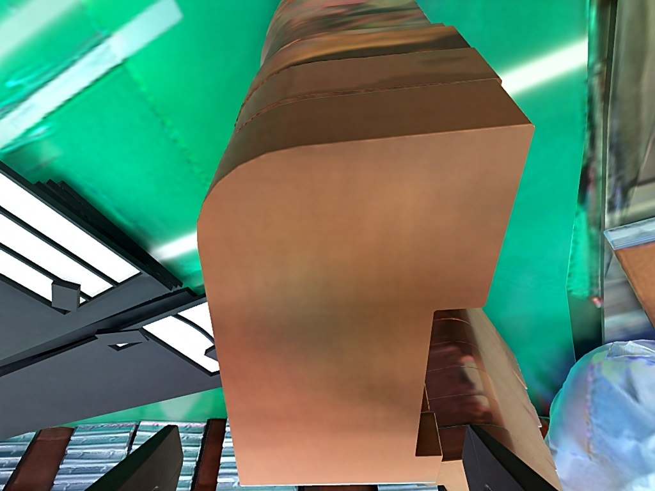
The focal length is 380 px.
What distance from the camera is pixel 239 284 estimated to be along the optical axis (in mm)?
68

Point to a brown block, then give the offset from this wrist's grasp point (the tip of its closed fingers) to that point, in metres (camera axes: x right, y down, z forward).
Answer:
(293, 204), offset (-0.004, -0.062, -0.055)

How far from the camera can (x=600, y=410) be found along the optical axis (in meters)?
0.287

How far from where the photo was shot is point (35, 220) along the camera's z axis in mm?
215

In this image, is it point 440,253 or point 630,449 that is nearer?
point 440,253

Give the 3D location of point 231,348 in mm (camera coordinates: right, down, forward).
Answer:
(-21, 23, 83)

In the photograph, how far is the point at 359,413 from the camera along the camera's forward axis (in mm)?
106

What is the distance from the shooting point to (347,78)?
63 millimetres

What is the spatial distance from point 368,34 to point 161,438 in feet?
0.358

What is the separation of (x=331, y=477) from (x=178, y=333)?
0.641 feet

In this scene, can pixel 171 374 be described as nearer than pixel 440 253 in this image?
No

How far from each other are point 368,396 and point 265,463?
6.5 centimetres

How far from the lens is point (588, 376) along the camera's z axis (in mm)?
300

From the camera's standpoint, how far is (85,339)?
32.2 cm

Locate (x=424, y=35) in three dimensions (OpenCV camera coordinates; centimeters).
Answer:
(1.9, -4.2, 7.6)

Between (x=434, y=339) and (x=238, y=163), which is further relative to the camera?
(x=434, y=339)

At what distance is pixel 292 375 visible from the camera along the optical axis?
9.1 cm

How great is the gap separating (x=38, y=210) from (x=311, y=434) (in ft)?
0.643
